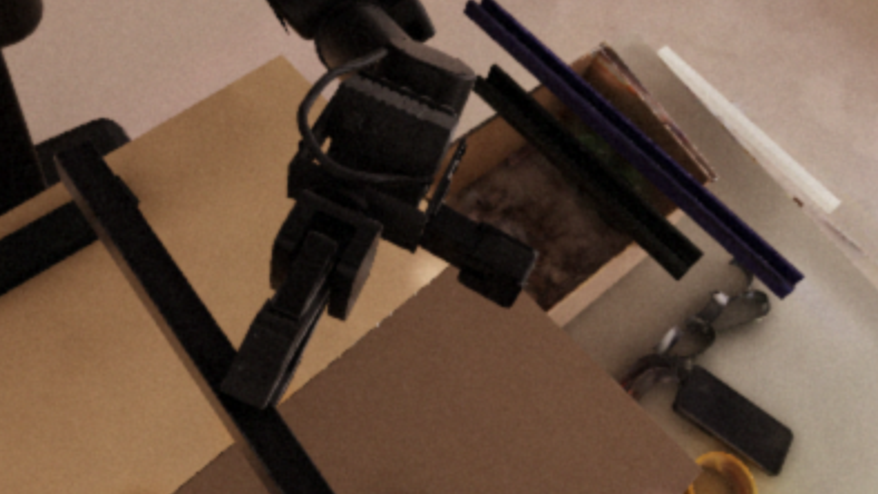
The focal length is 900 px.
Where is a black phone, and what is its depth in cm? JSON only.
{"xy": [729, 423], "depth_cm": 112.8}
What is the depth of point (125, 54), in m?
2.113
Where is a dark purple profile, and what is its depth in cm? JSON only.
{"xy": [500, 21], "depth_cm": 115.9}
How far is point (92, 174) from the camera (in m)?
0.565
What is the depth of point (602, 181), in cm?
105.5
